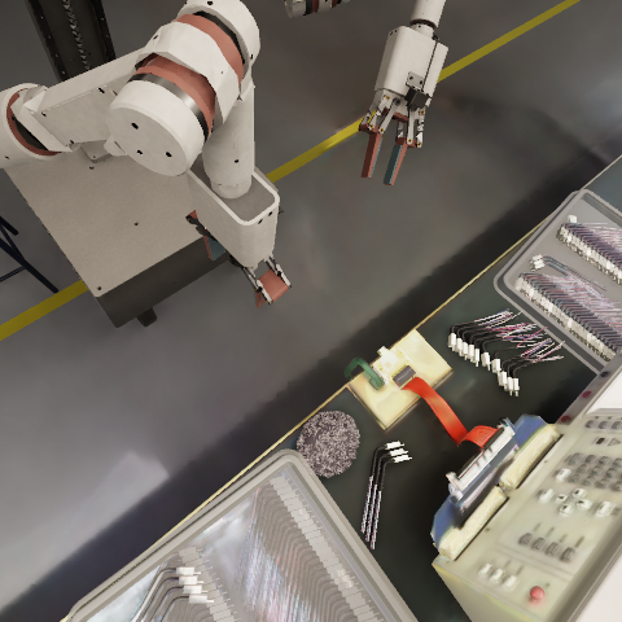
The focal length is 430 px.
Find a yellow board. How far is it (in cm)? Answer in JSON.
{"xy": [389, 395], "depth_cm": 60.8}
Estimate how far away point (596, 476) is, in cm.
41.2
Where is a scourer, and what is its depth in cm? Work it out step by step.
Position in the image: (325, 449)
Edges: (312, 417), (349, 466)
Apparent span = sqrt((349 - 312)^2 + (466 - 417)^2) = 61 px
Actual span ≈ 7.6 cm
Distance = focal length * actual span / apparent span = 430 * 7.6 / 61 = 53.6 cm
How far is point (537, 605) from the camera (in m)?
0.335
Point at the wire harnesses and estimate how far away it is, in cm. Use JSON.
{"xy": [581, 310], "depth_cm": 70.1}
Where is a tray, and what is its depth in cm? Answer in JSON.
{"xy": [252, 573], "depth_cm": 47.1}
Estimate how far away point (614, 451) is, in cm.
42.6
